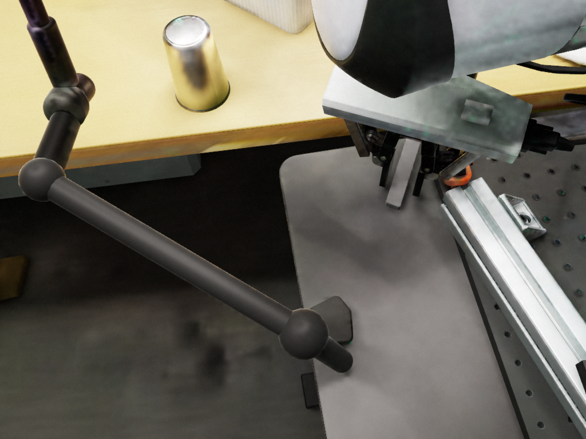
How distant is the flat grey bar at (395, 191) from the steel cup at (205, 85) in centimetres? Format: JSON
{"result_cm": 23.6}

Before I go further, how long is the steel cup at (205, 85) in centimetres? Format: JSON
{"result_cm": 10.7}

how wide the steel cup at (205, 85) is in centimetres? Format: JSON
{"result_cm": 5.6}

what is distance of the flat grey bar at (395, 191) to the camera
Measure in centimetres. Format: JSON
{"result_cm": 56.0}

